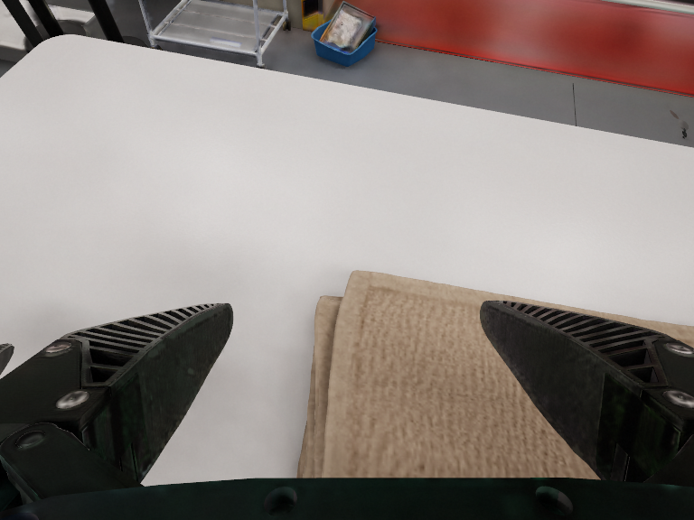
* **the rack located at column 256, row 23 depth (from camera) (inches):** 64
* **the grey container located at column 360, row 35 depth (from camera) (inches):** 72
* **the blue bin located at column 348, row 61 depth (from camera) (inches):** 72
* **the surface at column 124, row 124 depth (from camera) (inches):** 17
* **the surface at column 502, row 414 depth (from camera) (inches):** 10
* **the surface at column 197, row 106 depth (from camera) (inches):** 18
